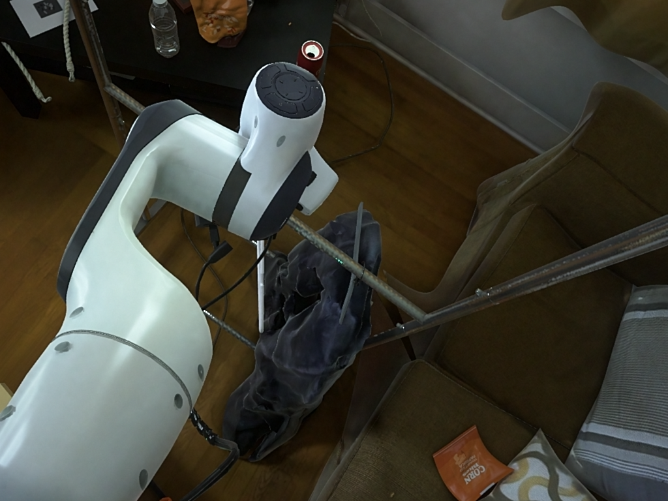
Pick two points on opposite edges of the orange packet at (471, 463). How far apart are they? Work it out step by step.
Actual span ≈ 12.4 cm
Endpoints: (445, 484), (487, 451)
Span in pixels = sqrt((487 - 445)^2 + (484 - 451)^2) = 53 px
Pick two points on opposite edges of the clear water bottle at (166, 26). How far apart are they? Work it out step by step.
Actual span ≈ 6.2 cm
Endpoints: (152, 30), (176, 25)
Span in pixels = sqrt((176 - 152)^2 + (30 - 25)^2) = 25 px
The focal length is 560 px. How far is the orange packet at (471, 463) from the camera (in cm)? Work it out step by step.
Distance = focal length * actual span / span in pixels = 560 * 12.4 / 53 = 131.0 cm
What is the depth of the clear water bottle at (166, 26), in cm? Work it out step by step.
Distance = focal length * actual span / span in pixels = 560 * 6.2 / 25 = 138.9 cm
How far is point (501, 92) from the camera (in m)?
1.98
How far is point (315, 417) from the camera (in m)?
1.74
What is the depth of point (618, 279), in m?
1.56
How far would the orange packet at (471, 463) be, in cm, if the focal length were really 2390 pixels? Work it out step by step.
Distance = focal length * actual span / span in pixels = 2390 * 12.4 / 53 = 559.2 cm
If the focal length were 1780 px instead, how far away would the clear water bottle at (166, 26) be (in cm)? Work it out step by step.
Distance = focal length * actual span / span in pixels = 1780 * 6.2 / 25 = 441.4 cm
